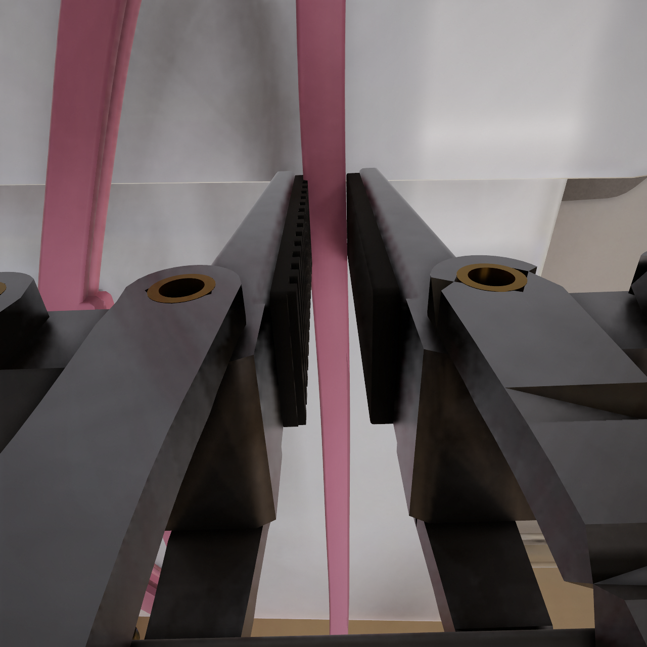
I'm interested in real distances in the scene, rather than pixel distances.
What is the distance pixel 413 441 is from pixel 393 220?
3.7 centimetres

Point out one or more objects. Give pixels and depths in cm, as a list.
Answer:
- hanger (332, 263): 11.1 cm

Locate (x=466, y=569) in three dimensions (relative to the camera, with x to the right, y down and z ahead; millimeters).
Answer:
(14, 25, 45)

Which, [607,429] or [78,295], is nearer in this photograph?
[607,429]

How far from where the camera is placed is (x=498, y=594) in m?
0.043

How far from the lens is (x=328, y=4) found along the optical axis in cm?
8.2

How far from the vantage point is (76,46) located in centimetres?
8.6

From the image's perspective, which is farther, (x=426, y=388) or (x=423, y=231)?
(x=423, y=231)

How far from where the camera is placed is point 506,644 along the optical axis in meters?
0.019

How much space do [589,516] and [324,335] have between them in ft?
0.342

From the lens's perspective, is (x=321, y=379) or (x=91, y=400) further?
(x=321, y=379)

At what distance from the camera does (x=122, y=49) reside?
0.299 ft

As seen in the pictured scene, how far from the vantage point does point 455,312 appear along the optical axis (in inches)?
1.39

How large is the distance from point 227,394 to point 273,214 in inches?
1.68

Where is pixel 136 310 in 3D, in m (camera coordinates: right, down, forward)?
(-0.015, -0.001, 0.037)

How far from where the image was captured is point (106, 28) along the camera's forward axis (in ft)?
0.276

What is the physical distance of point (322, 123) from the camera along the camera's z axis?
9.3 cm

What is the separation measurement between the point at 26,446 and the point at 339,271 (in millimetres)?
92
